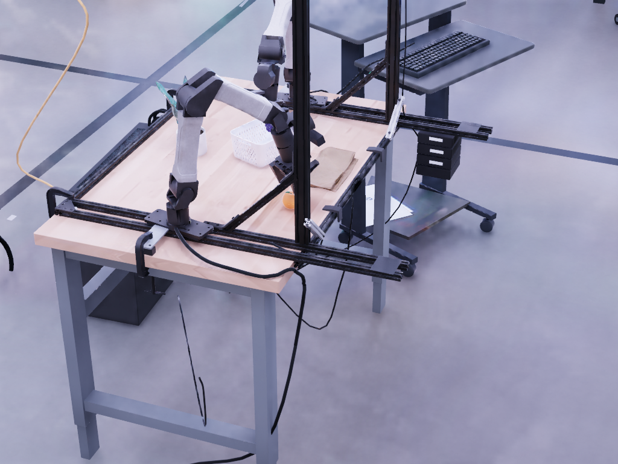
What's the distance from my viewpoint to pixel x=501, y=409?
3.99 m
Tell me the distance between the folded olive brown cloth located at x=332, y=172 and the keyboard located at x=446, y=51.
0.93 m
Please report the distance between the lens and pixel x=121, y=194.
3.55 m
